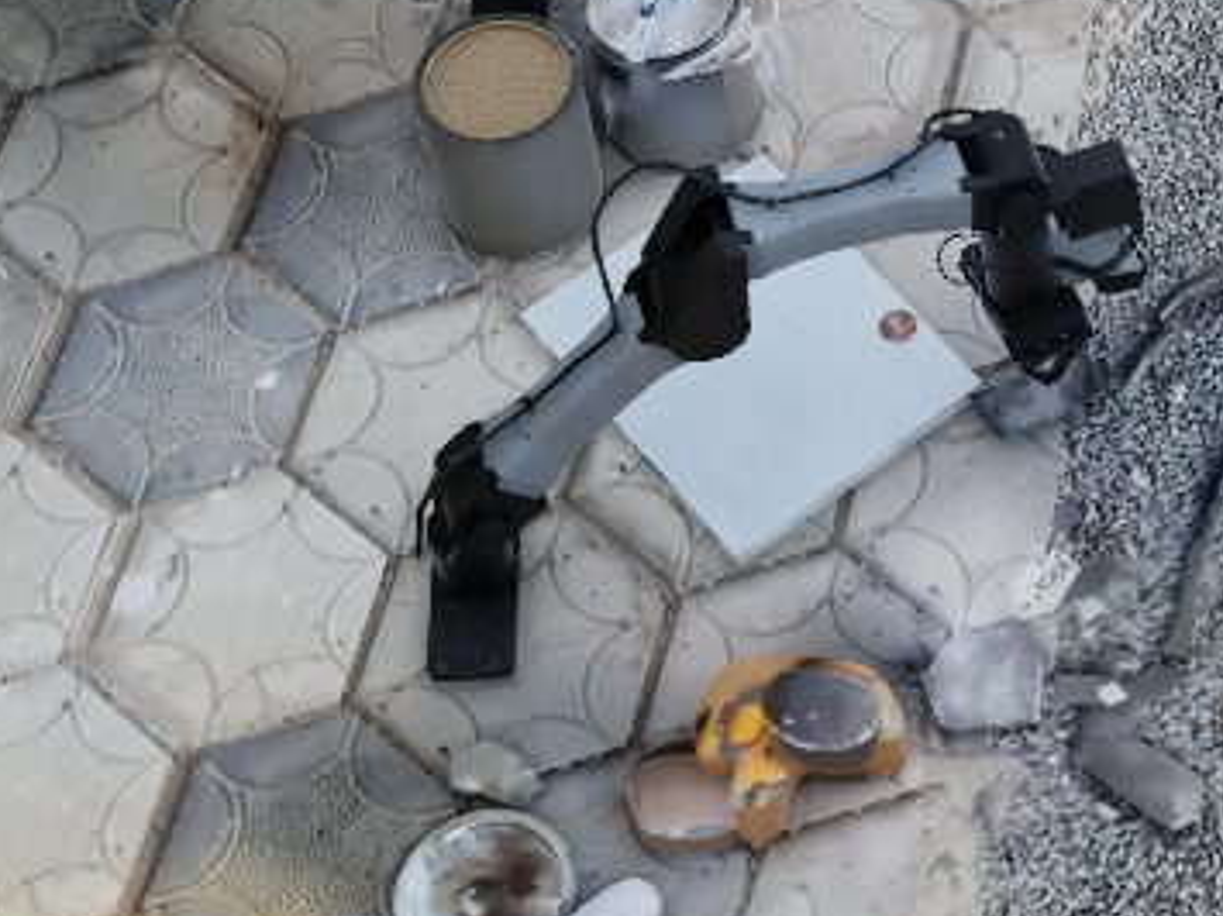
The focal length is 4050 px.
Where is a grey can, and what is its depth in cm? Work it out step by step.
Position in the image: (484, 211)
Endpoints: (430, 157), (588, 117)
Size in pixels = √((588 - 430)² + (157 - 117)²) = 163 px
Physical size ≈ 13.6 cm
Depth = focal length × physical size / size in pixels = 4050 × 13.6 / 163 = 337.9 cm
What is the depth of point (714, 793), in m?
3.11
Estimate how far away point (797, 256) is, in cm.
305.3
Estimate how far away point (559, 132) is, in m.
3.38
